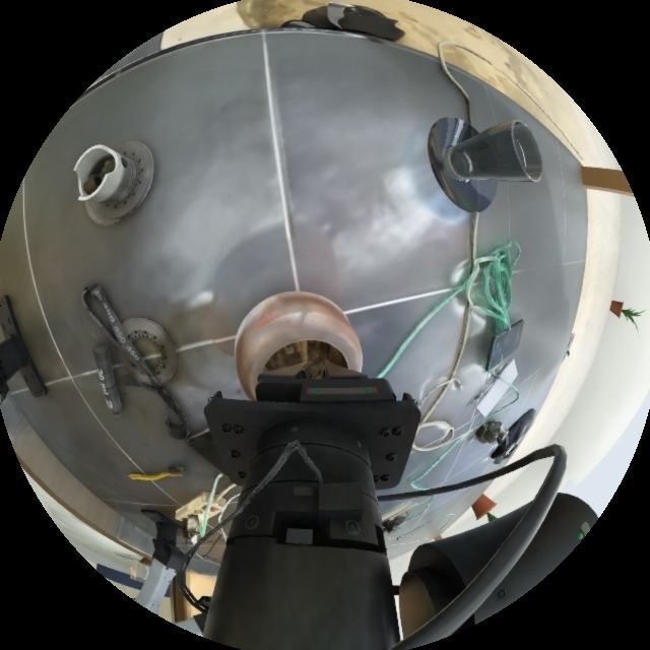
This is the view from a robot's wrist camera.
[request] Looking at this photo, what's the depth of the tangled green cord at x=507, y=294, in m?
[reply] 0.352
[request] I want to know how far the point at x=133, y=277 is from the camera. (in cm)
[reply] 20.0
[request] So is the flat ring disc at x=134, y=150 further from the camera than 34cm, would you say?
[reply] No.
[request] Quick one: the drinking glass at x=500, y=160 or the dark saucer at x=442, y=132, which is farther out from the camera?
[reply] dark saucer
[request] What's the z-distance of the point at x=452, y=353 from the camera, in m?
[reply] 0.379
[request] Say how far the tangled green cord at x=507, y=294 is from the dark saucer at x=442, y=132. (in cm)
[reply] 31.7
